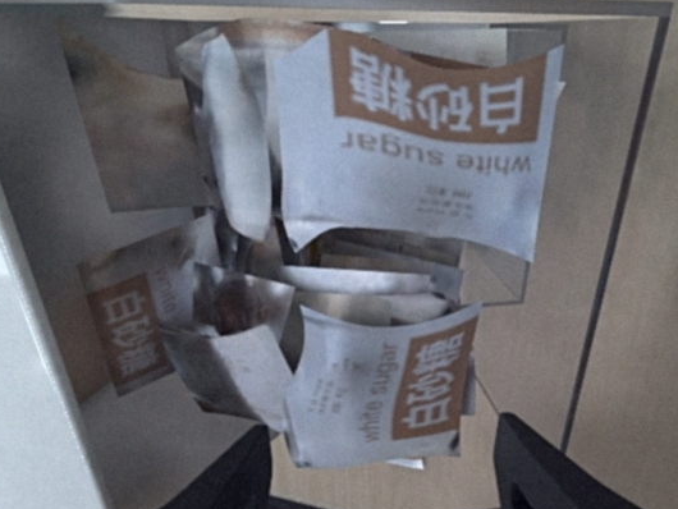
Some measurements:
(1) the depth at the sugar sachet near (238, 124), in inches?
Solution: 4.9
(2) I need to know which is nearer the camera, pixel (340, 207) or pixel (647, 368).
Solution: pixel (340, 207)
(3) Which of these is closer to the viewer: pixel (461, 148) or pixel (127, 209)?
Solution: pixel (461, 148)
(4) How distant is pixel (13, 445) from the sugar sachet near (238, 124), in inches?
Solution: 3.7
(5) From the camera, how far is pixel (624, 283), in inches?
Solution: 11.4
